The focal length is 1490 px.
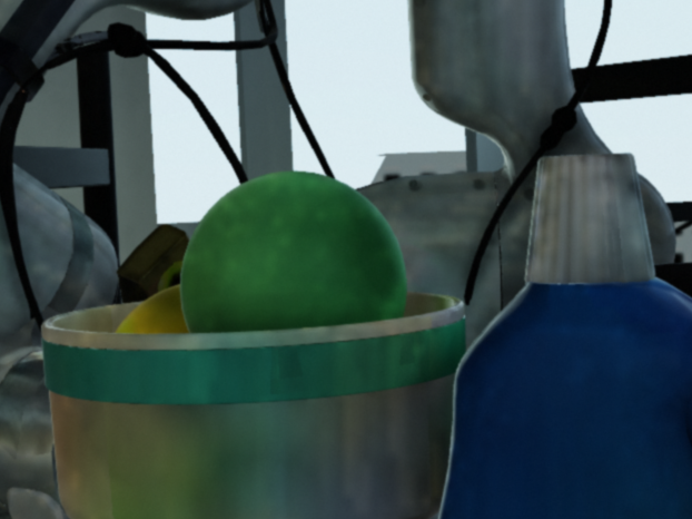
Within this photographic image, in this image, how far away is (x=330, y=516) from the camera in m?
0.39

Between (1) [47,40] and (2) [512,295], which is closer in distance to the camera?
(1) [47,40]

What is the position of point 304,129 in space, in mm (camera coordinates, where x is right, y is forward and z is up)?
(-29, 1033, 90)

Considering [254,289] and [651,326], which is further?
[254,289]

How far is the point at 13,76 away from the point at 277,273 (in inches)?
16.11

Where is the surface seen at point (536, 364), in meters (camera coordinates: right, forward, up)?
(0.036, 0.280, -0.020)

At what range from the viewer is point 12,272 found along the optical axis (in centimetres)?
77.1

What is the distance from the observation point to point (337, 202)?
0.40m

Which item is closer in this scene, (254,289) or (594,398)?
(594,398)

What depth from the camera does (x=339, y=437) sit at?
0.39m

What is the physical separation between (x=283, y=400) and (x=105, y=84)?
1.14m

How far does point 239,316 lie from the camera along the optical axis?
39.3cm

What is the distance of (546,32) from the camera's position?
3.329 ft

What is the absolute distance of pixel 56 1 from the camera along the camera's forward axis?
772 millimetres

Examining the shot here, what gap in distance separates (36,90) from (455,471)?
0.53m

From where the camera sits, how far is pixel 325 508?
1.271 ft
